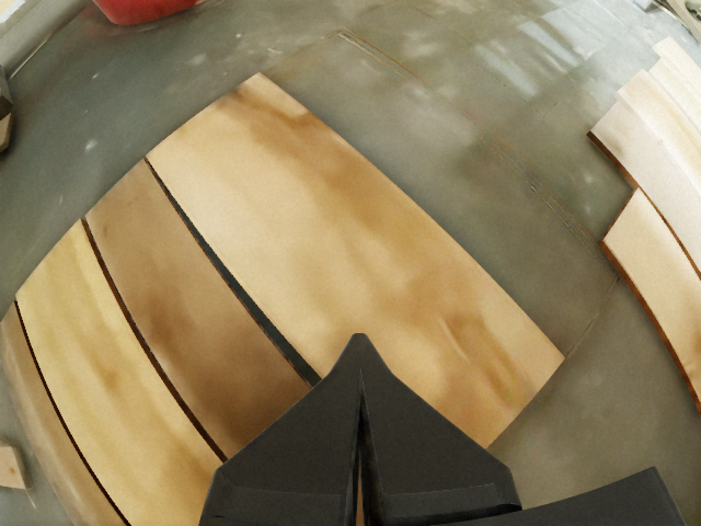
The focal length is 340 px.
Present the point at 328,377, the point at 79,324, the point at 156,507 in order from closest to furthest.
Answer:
1. the point at 328,377
2. the point at 156,507
3. the point at 79,324

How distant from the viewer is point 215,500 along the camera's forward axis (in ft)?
0.115

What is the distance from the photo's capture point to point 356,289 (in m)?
0.139

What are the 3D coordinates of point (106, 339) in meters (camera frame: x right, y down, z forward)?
(-0.119, 0.037, 0.136)

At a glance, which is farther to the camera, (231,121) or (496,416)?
(231,121)

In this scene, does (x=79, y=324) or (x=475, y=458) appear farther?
(x=79, y=324)

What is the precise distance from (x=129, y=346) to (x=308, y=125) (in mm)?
138

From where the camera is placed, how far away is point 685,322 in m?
0.127

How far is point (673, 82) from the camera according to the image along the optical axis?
6.91 inches

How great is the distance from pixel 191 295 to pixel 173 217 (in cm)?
4.1

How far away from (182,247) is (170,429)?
0.084 m

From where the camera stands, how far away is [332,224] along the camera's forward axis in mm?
147

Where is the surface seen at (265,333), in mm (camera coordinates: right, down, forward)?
(-35, 29, 136)

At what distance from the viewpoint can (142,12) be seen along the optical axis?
0.193 metres

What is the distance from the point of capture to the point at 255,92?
0.168 metres

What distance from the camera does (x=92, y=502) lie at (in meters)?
0.113

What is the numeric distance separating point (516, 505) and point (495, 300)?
0.111 metres
